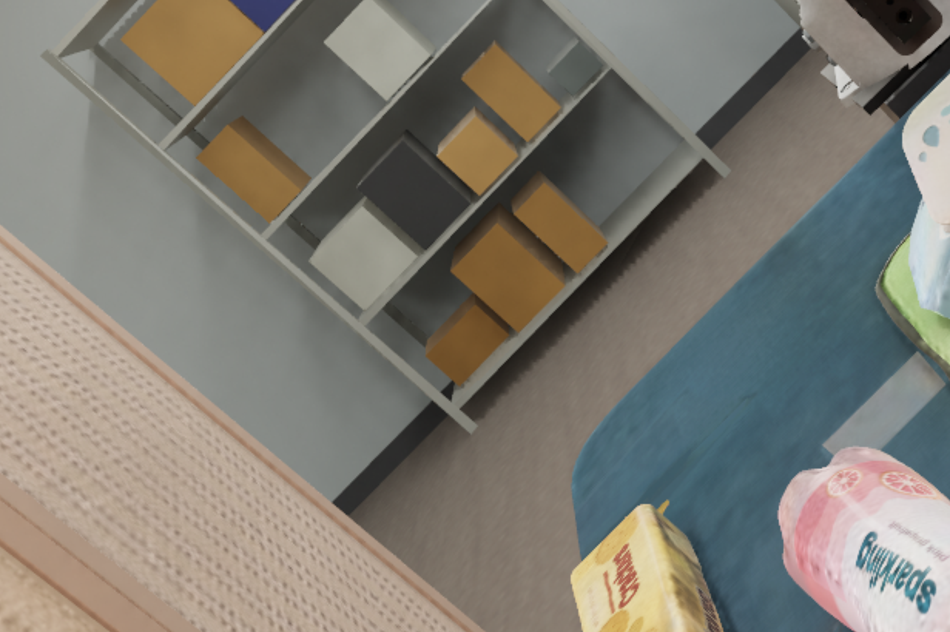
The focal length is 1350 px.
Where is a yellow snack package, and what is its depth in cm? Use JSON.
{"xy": [659, 628], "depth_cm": 63.2}
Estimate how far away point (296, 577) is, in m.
1.221
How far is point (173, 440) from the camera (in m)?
1.262
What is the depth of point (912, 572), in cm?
45.6
